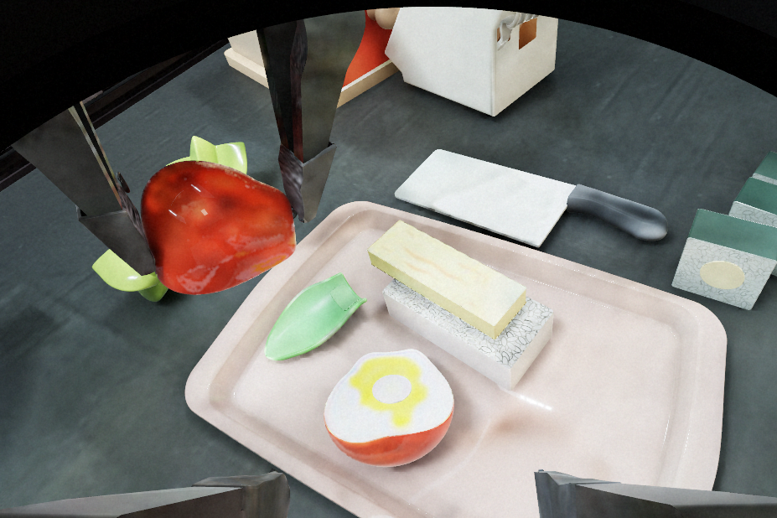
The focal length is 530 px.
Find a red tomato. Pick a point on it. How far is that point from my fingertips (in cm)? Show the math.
Where the fingertips would meet: at (410, 483), depth ≈ 14.4 cm
Red tomato: at (198, 220), depth ≈ 17.0 cm
Ahead = object depth - fingertip depth = 17.0 - 14.4 = 2.6 cm
Right of the fingertips ≈ -6.9 cm
Down from the fingertips ≈ -7.3 cm
Total distance = √(ahead² + right² + down²) = √(2.6² + (-6.9)² + (-7.3)²) = 10.4 cm
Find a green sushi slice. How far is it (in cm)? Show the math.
Position in the image: (717, 246)
Edges: (716, 299), (741, 218)
Apparent size = √((741 - 716)² + (299 - 218)²) = 85 px
Physical size ≈ 4.1 cm
Distance from the camera = focal length × physical size / apparent size = 530 × 4.1 / 85 = 25.6 cm
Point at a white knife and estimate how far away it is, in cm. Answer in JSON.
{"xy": [447, 194], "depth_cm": 32.7}
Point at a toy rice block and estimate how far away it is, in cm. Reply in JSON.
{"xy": [432, 322], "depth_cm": 24.3}
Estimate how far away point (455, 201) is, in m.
0.321
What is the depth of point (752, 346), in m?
0.241
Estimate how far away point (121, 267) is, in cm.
28.3
